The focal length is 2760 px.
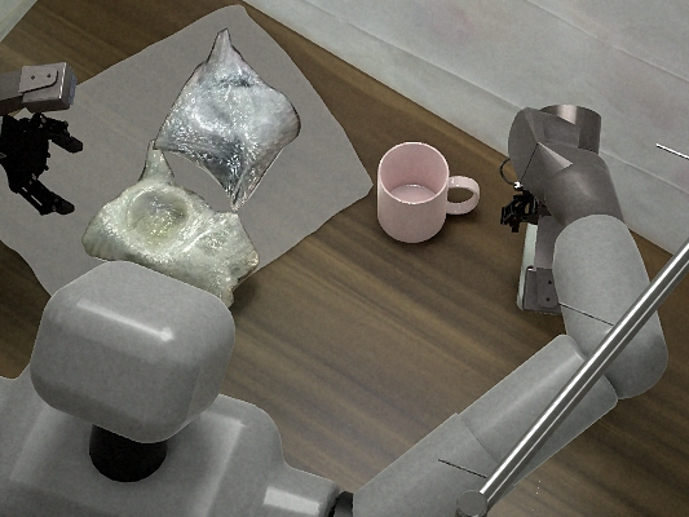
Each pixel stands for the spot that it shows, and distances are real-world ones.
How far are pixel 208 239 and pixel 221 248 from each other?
0.018 meters

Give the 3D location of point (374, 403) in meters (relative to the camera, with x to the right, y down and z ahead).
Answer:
(0.033, 0.163, 3.097)

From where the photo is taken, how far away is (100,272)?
2417mm

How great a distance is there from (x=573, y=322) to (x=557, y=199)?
0.641 feet

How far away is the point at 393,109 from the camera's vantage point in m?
3.275

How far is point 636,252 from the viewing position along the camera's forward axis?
2.632m

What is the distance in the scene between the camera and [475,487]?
2.524m

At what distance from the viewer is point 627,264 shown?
2596 mm

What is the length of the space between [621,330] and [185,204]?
123.5cm

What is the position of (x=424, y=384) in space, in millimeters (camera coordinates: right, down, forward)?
(90, 142, 3108)

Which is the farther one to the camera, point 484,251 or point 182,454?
point 484,251

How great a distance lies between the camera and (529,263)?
123.46 inches

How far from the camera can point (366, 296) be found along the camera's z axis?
315.9 centimetres

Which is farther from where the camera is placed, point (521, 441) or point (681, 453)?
point (681, 453)

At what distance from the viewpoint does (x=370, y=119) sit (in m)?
3.268

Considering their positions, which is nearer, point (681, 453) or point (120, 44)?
point (681, 453)

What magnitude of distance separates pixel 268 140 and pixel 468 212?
25.5cm
